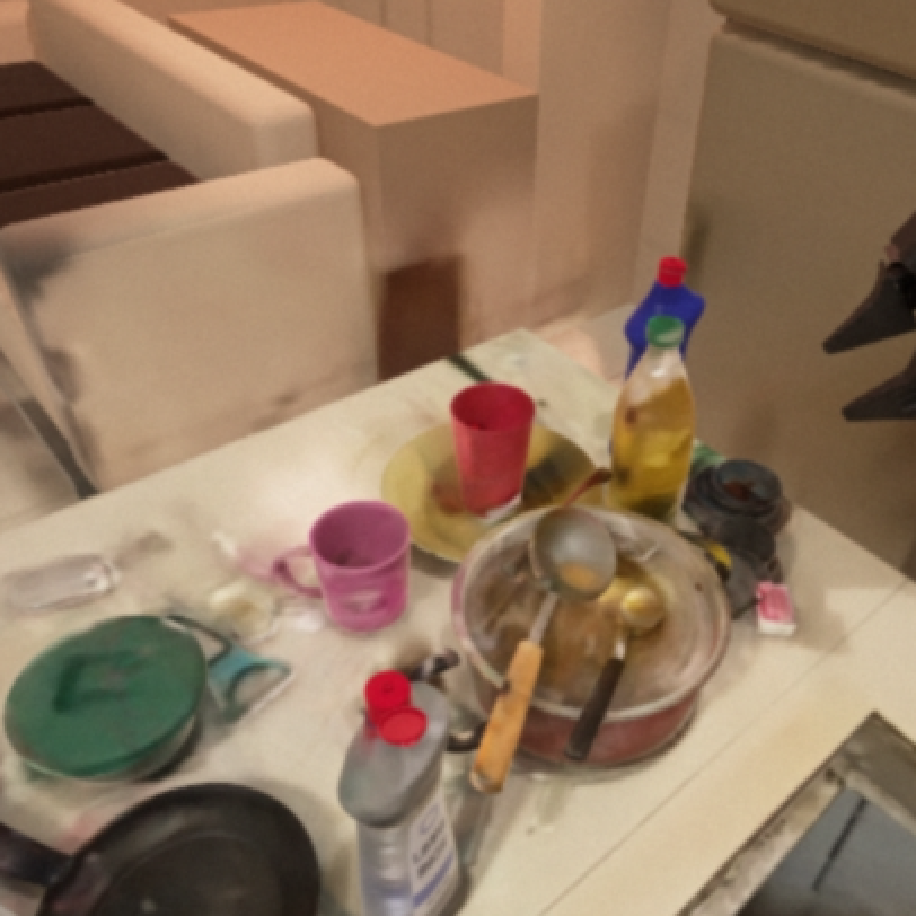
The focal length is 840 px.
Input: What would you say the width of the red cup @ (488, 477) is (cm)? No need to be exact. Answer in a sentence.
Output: For the red cup @ (488, 477), the width is 7 centimeters.
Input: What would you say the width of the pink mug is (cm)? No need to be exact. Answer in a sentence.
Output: For the pink mug, the width is 10 centimeters.
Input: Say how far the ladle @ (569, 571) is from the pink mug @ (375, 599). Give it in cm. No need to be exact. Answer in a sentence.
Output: Going straight from the ladle @ (569, 571) to the pink mug @ (375, 599) covers 17 centimeters.
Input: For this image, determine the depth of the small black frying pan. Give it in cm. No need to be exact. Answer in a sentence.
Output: The z-distance from the camera to the small black frying pan is 57 centimeters.
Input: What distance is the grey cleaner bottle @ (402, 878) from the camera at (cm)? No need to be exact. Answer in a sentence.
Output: From the lens, the grey cleaner bottle @ (402, 878) is about 52 centimeters away.
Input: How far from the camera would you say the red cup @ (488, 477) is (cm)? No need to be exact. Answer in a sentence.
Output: The red cup @ (488, 477) sits 83 centimeters from the camera.
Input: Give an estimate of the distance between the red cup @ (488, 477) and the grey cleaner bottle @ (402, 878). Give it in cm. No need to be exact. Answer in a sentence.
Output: In the real scene, the red cup @ (488, 477) and the grey cleaner bottle @ (402, 878) are separated by 40 centimeters, point to point.
